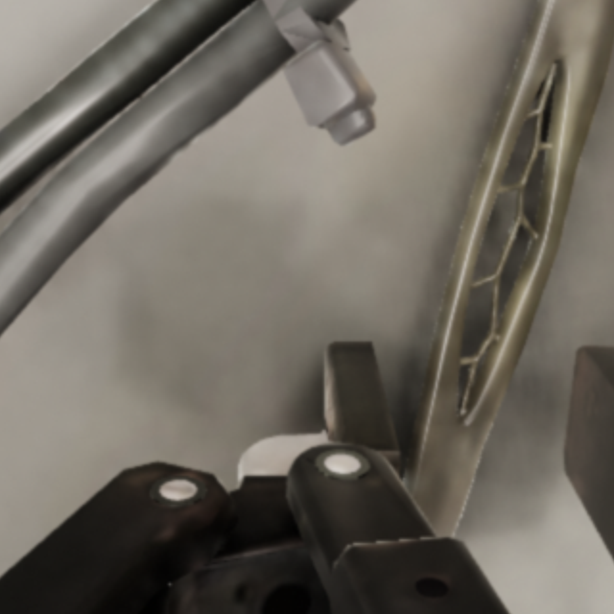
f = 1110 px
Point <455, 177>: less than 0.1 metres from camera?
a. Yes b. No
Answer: b
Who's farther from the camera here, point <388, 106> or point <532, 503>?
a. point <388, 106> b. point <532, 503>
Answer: b
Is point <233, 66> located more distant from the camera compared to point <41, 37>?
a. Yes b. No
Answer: b
